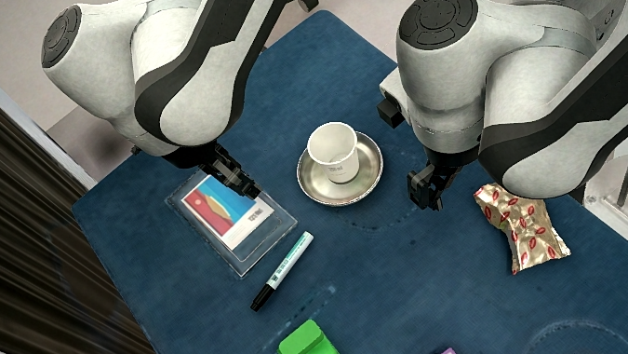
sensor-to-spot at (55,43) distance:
61.1cm.
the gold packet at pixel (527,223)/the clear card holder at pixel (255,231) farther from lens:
The clear card holder.
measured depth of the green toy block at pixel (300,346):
83.9cm.
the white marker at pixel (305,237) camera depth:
96.1cm.
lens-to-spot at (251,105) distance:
113.7cm.
